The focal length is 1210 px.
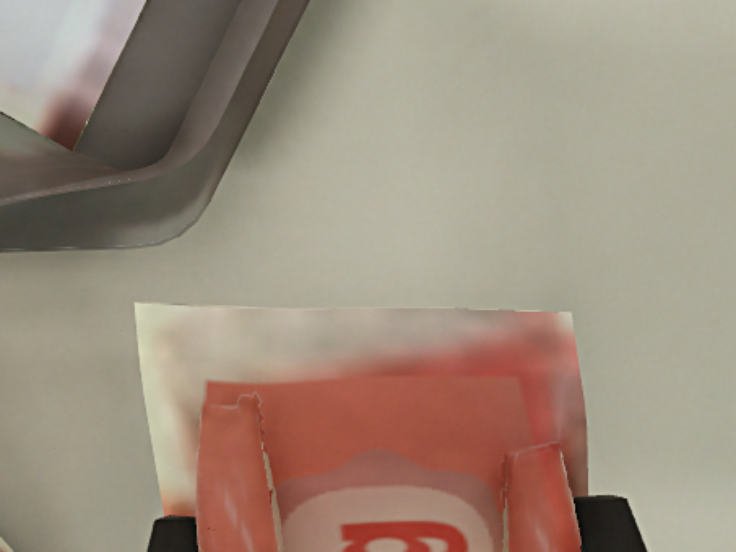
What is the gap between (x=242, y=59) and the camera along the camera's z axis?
20.1 cm

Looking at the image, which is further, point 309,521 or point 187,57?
point 187,57

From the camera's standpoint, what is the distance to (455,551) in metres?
0.172

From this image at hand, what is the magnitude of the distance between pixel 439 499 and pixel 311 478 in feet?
0.060

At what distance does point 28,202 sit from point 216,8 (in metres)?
0.047

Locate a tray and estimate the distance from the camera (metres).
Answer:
(169,119), 0.217 metres

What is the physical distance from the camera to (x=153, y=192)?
203mm

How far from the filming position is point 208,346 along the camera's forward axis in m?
0.169

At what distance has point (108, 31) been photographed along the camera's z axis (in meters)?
0.211

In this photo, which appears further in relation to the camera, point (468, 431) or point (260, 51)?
point (260, 51)

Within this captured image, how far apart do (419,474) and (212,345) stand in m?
0.035

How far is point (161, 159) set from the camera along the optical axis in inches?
8.52

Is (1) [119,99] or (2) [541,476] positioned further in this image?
(1) [119,99]

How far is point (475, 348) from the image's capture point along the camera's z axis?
0.559 feet

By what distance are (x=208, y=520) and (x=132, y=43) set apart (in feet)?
0.307

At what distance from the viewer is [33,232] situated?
0.669ft

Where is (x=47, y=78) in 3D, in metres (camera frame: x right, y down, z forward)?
(-0.057, -0.035, 0.213)

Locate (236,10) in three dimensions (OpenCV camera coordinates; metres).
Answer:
(-0.023, -0.047, 0.212)
